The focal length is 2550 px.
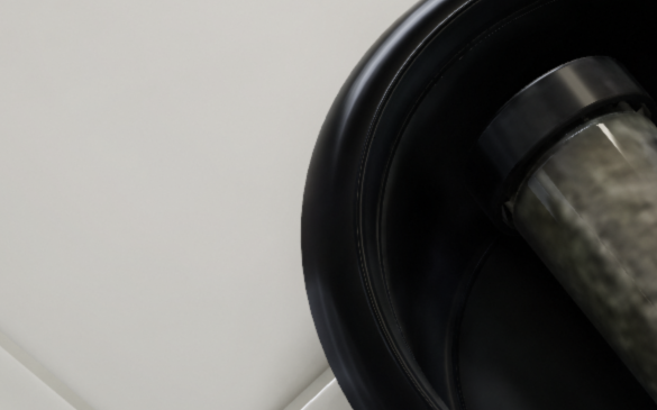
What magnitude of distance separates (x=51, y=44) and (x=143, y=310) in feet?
0.270

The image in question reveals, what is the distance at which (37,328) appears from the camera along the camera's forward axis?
57.9 cm

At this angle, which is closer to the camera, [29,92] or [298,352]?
[298,352]

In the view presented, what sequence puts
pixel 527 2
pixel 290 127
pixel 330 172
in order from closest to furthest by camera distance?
pixel 330 172 → pixel 527 2 → pixel 290 127

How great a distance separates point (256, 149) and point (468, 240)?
5.8 cm

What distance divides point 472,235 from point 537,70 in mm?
41

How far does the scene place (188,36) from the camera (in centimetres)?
62.9

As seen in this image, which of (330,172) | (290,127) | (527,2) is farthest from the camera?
(290,127)

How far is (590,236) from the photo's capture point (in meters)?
0.548

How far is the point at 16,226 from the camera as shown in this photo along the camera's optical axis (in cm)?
59.5

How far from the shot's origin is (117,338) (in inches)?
22.72

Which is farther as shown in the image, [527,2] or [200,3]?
[200,3]

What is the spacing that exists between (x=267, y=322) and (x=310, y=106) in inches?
2.49

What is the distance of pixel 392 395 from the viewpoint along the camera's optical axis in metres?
0.501

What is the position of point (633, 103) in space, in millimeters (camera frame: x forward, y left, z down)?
(568, -68, -23)

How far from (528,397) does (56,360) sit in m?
0.106

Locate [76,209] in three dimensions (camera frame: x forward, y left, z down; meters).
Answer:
(0.598, 0.059, 0.001)

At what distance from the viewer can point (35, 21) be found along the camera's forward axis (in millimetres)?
631

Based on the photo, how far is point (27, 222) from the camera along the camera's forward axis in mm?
596

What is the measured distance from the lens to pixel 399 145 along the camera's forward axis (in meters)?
0.549

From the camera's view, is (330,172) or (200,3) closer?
(330,172)

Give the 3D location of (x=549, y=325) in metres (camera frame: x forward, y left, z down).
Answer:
(0.576, -0.050, 0.027)

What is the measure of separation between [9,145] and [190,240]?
0.052m
